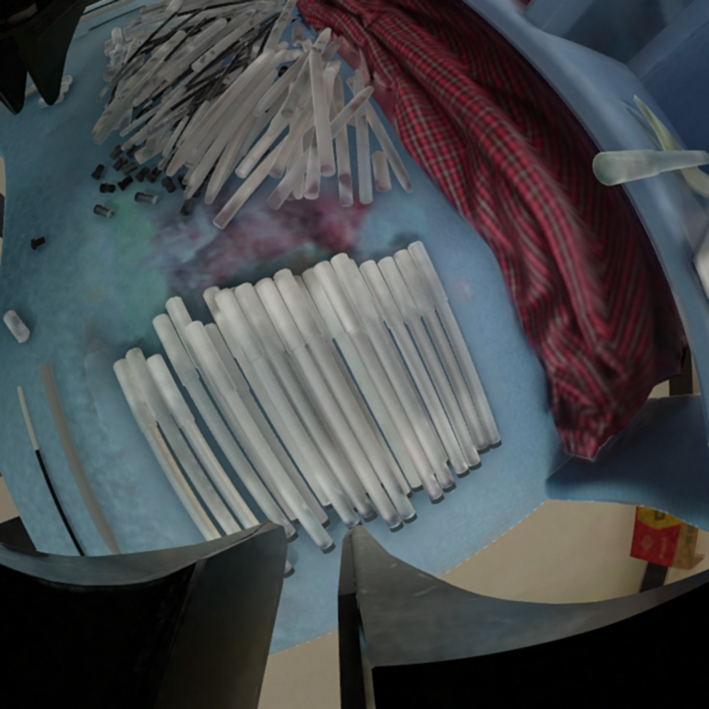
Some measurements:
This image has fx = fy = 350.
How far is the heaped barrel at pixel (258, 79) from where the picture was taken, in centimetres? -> Around 18.4 centimetres
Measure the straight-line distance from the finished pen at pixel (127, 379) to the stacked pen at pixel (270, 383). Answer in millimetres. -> Around 82 millimetres
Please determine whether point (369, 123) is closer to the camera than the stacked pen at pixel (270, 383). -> No
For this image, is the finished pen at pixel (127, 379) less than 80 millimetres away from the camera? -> No
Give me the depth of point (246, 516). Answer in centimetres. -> Around 16.7 centimetres
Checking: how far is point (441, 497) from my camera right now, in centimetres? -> Around 18.4 centimetres
